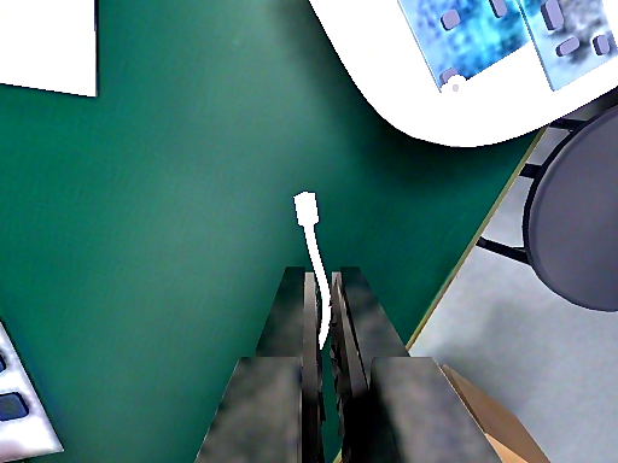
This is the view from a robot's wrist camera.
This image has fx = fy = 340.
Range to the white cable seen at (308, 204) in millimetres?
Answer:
66 millimeters.
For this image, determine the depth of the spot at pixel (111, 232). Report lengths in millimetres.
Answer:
124 millimeters.
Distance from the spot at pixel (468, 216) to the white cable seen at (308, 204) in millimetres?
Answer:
81 millimeters.
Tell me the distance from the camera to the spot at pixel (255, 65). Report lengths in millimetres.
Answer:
109 millimeters.
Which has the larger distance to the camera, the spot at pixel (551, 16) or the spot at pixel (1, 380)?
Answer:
The spot at pixel (1, 380).
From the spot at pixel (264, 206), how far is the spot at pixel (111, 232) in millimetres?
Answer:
57 millimeters.
